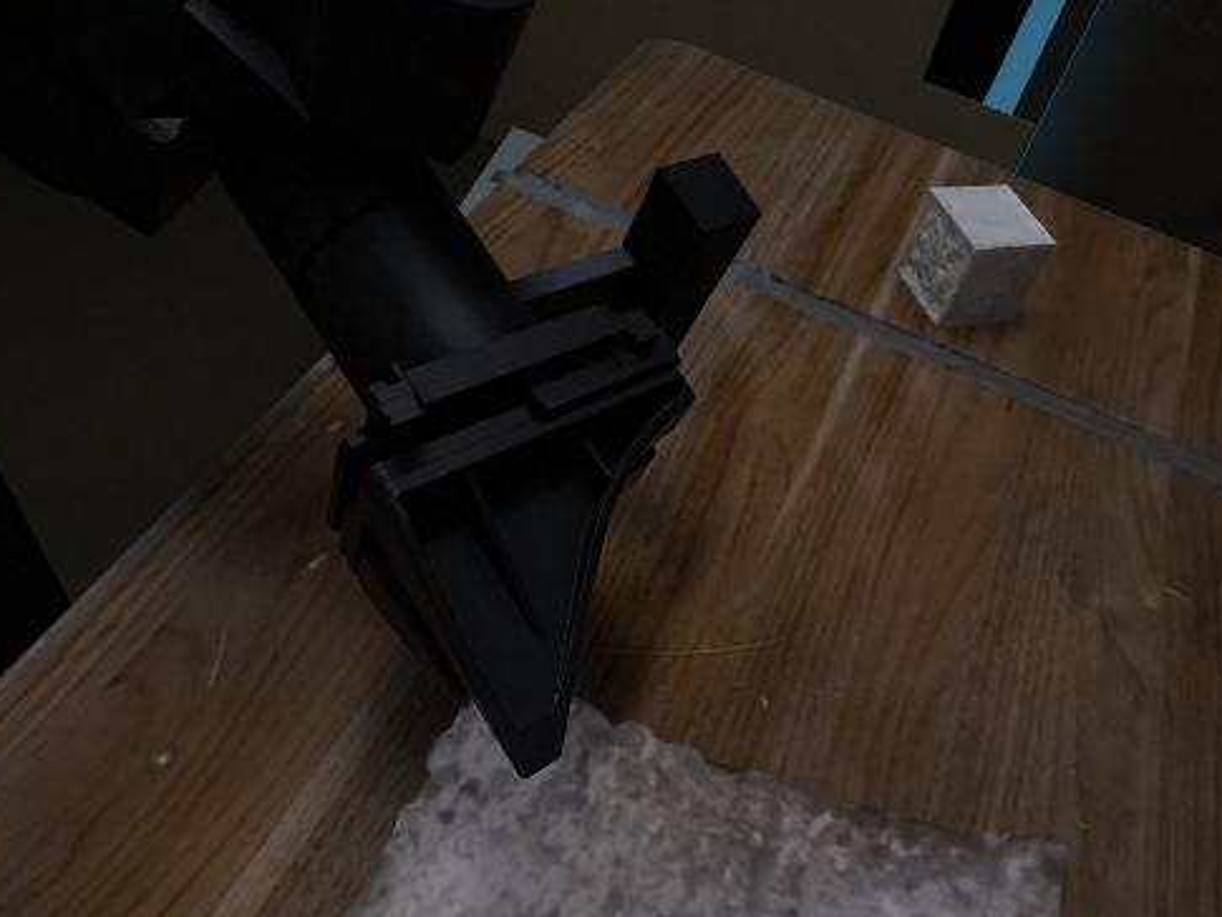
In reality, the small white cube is 0.073 metres wide.
